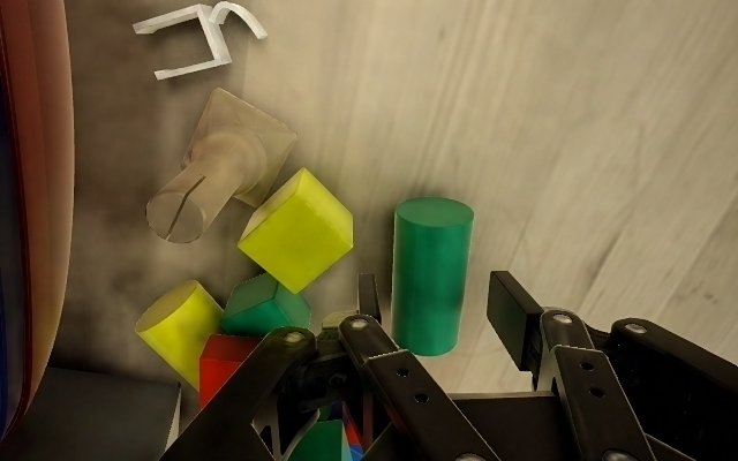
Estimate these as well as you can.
Based on the hand-eye camera, up or down to aim at the spot at (432,362)? Down from the camera's view.
Up-down offset from the TCP line to the spot at (639,179), per the wrist camera in centimetres? 4.4 cm up.
What translation of the gripper, in its own frame, lands the fingertips on the spot at (720,73) in centimetres? To get to the spot at (720,73): 10.7 cm right, 8.5 cm up and 0.7 cm forward.
To get my fingers lined up with the spot at (639,179), which way and how far do I move sideways in centimetres? Probably 8.8 cm right.
How far does the hand have to reach forward to get level with the spot at (639,179) in centimetres? Looks like 1.2 cm.
